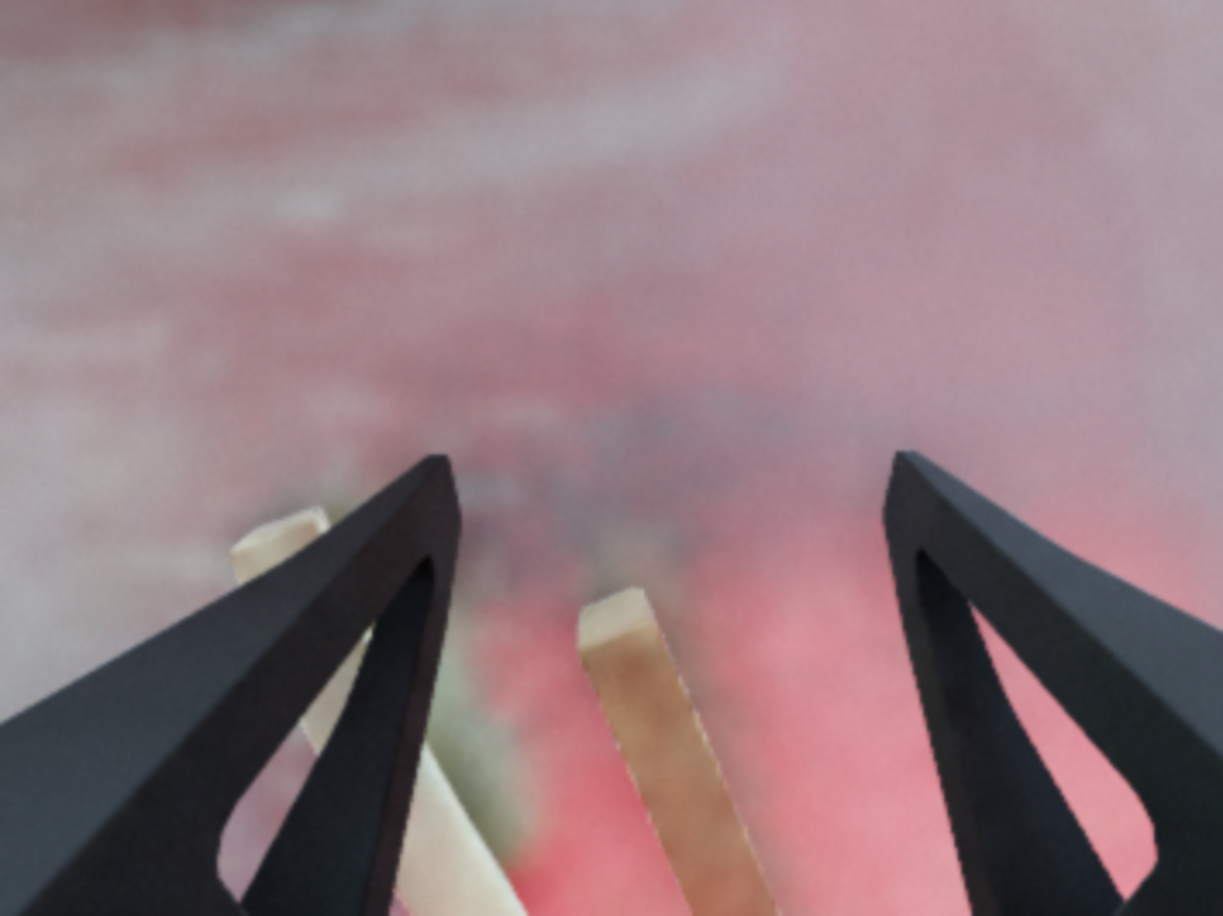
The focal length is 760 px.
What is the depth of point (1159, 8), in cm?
14.0
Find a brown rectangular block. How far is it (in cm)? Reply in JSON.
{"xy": [701, 852], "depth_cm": 12.4}
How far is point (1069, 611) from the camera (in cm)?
6.8
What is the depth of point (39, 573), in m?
0.136
